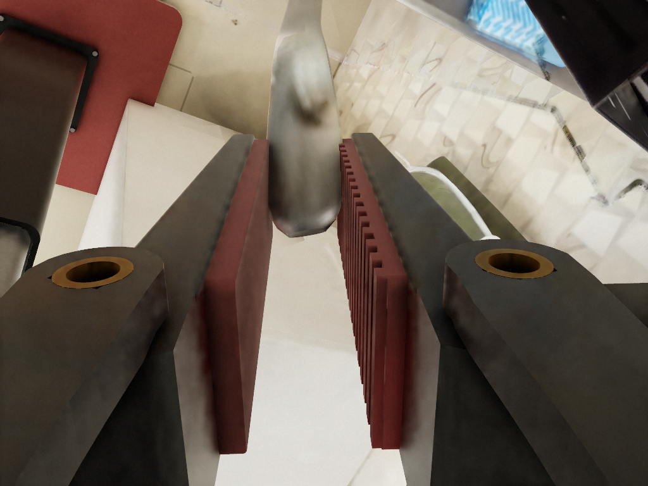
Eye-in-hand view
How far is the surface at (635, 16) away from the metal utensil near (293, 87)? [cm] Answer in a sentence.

The 3D distance between the surface at (635, 16) and the metal utensil near (293, 87) comes to 26.2cm.

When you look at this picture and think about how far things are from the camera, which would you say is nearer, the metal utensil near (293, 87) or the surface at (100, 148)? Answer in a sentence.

Depth-wise, of the metal utensil near (293, 87) and the surface at (100, 148), the nearer is the metal utensil near (293, 87).

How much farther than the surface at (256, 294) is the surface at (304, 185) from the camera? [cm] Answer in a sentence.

The surface at (304, 185) is more remote from the camera than the surface at (256, 294) by 3.1cm.

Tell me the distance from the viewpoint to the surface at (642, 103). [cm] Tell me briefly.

The camera depth at the surface at (642, 103) is 37.9cm.

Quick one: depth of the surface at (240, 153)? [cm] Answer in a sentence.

As far as I can tell, the surface at (240, 153) is 10.5cm from the camera.

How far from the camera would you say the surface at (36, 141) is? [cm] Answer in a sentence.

As far as I can tell, the surface at (36, 141) is 79.7cm from the camera.

